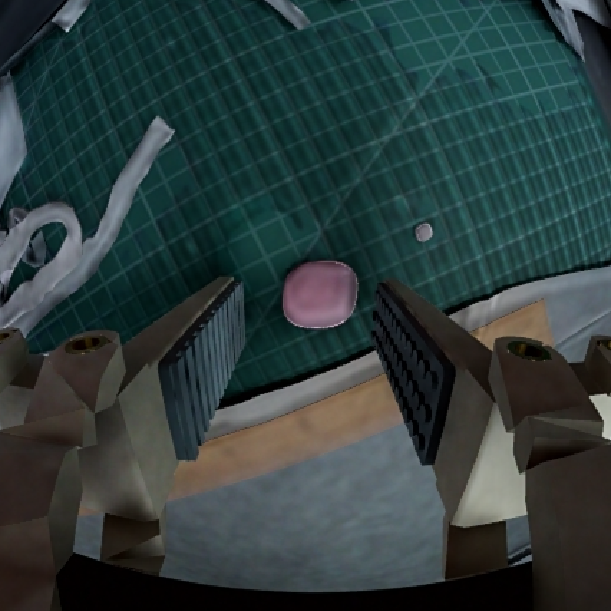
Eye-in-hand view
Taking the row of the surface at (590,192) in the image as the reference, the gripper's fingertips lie below it.
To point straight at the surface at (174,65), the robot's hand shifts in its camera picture up.
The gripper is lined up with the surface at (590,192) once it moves 11.6 cm right and 4.6 cm up.
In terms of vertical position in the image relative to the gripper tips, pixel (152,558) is further down.
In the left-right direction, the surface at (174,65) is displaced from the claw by 4.8 cm left.
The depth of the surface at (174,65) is 9.7 cm.
